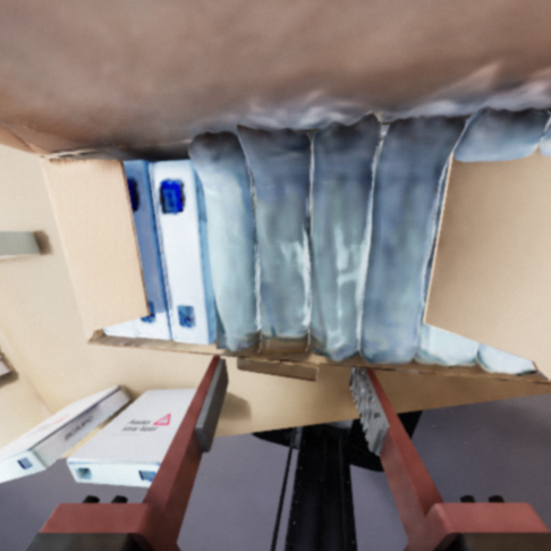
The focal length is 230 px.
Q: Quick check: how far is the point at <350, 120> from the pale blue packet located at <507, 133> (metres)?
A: Somewhere around 0.04 metres.
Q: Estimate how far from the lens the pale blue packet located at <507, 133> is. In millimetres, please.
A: The camera is 71 millimetres from the pale blue packet located at <507, 133>.
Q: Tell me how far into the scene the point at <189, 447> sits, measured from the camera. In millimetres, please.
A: Depth: 81 millimetres.
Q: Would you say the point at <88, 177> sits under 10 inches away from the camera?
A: yes
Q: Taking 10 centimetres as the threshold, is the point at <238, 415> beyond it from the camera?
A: yes
